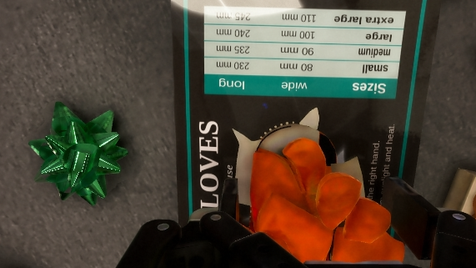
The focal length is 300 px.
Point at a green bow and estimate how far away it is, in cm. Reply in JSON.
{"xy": [70, 153], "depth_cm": 19.7}
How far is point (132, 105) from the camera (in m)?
0.215
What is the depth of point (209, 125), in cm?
16.0
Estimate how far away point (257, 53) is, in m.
0.150
